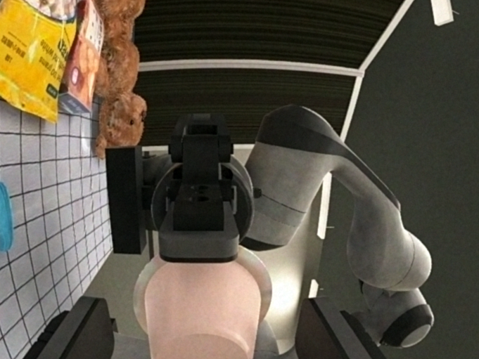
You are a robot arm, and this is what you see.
(1) What lateral and vertical jog brings the TCP onto the line toward the spot at (295,109) in cm? Digits only. Count right and down as positive.
Solution: [10.1, -8.0]
(2) What lateral and vertical jog brings the TCP onto the line toward the spot at (69,79) in cm? Digits only. Positive means right and down.
Solution: [-19.5, -13.7]
(3) What lateral and vertical jog brings the TCP onto the line toward the spot at (39,32) in cm? Digits only. Use signs: + is right and down.
Solution: [-18.9, -17.8]
(4) Tell me the along-axis distance from the gripper's tips to the spot at (39,32). Measure in cm. Digits only.
Solution: 21.4
(5) How far is the spot at (69,79) from where the picture was taken in cm? Digits only.
Solution: 35.4
(6) If the hand keeps moving straight where it points, how far until the fingertips are level with the spot at (295,109) in cm? Digits only.
Solution: 24.6
